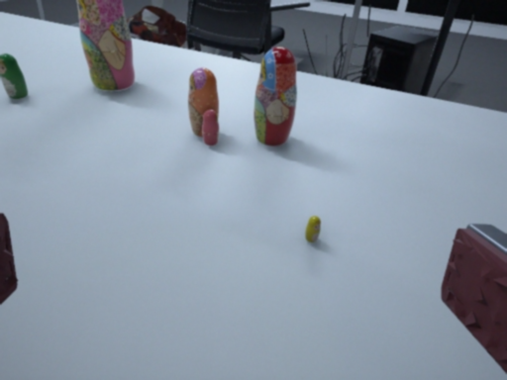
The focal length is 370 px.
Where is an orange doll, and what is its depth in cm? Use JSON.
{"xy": [209, 99], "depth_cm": 48.2}
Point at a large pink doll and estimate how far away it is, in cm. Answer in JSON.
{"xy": [103, 32], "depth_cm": 56.9}
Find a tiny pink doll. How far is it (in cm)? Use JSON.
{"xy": [209, 124], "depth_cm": 47.9}
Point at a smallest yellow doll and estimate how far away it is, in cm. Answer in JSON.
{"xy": [312, 229], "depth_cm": 34.8}
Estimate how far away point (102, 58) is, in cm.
59.1
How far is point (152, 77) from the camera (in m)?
0.694
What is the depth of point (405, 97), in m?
0.682
